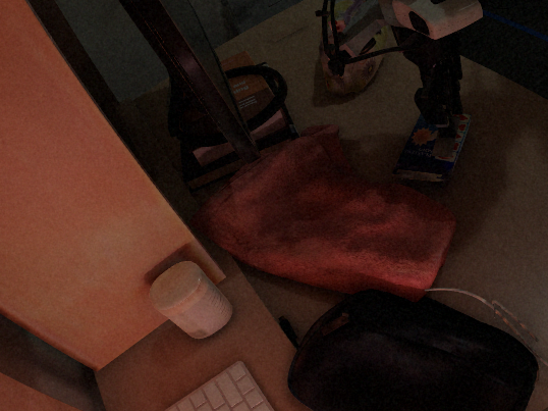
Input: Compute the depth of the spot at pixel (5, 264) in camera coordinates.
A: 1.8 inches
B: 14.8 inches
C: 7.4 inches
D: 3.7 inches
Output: B
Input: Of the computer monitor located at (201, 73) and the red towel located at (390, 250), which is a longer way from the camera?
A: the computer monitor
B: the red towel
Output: B
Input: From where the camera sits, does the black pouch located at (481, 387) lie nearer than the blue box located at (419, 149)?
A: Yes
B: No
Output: A
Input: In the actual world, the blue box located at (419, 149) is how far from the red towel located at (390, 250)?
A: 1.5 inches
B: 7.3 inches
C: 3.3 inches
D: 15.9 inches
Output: B
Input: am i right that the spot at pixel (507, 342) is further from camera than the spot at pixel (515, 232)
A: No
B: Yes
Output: A
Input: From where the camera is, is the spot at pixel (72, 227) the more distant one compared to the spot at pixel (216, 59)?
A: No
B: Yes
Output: A
